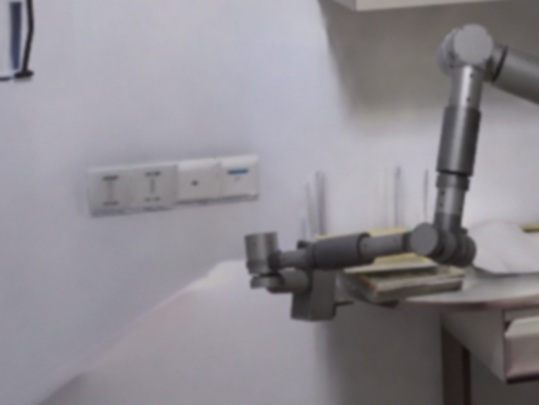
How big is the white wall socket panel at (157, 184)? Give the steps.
Actual size ≈ 35.0 cm
Endpoints: (87, 192), (259, 174)
Size in the image = √((259 - 87)² + (192 - 174)²) = 173 px
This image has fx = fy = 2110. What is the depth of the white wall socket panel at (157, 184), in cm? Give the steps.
Distance = focal length · actual size / size in the image = 2110 · 35.0 / 173 = 426.9 cm
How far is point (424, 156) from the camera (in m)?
4.444
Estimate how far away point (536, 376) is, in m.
4.178
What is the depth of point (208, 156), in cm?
429.1
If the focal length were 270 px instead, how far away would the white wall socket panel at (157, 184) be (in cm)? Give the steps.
Distance = focal length · actual size / size in the image = 270 · 35.0 / 173 = 54.6 cm
